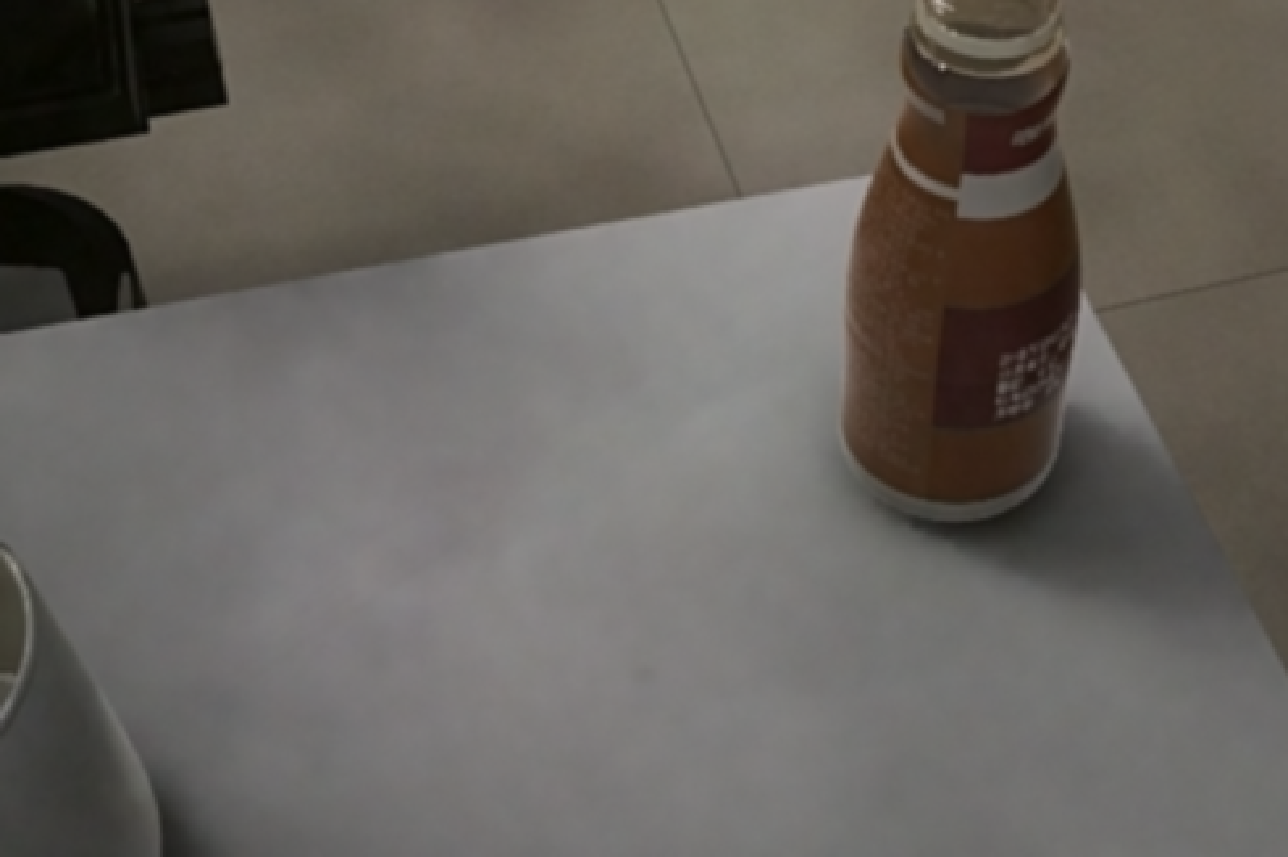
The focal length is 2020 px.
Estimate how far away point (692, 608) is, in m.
0.505
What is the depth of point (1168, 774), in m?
0.474
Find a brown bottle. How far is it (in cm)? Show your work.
Position in the image: (987, 177)
Opposite edges: (860, 215), (1077, 223)
Apparent span = sqrt((1077 - 860)^2 + (223 - 215)^2) = 217 px
Physical span: about 5.2 cm
Depth = focal length * physical span / apparent span = 2020 * 5.2 / 217 = 48.4 cm
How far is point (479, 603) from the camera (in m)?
0.505
